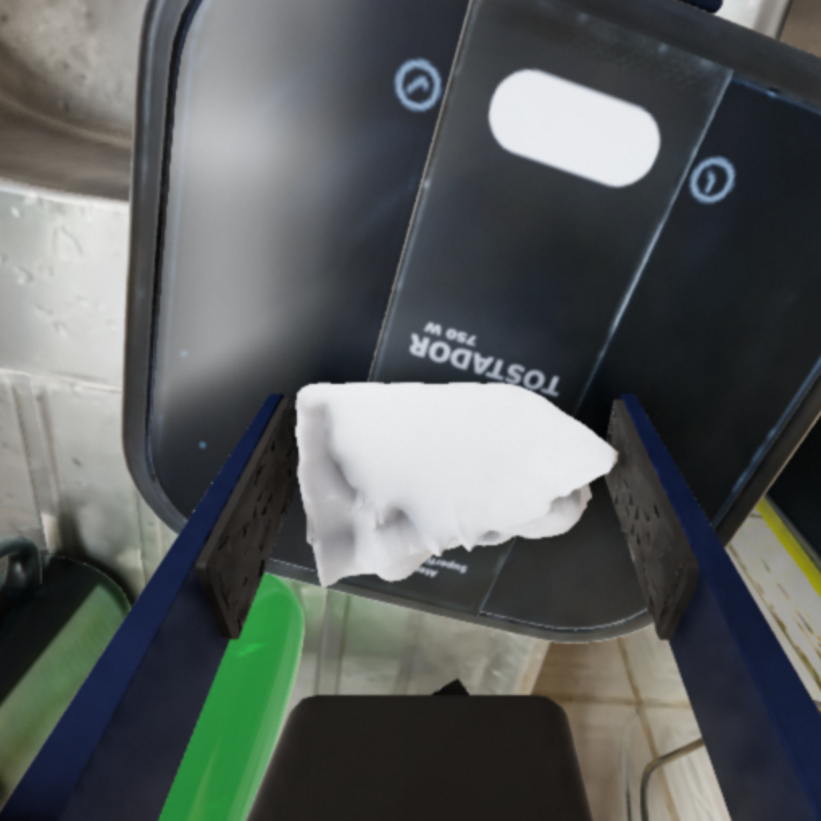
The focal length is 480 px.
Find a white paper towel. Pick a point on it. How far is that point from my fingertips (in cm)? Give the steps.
Where the fingertips would meet: at (452, 434), depth ≈ 13.8 cm
White paper towel: at (410, 502), depth ≈ 13.1 cm
Forward = object depth - fingertip depth = 13.1 - 13.8 = -0.7 cm
Right of the fingertips ≈ -1.1 cm
Down from the fingertips ≈ 1.8 cm
Distance = √(forward² + right² + down²) = √((-0.7)² + (-1.1)² + 1.8²) = 2.2 cm
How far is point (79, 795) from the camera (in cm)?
6.2
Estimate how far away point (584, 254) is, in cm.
12.6
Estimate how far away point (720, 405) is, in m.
0.14
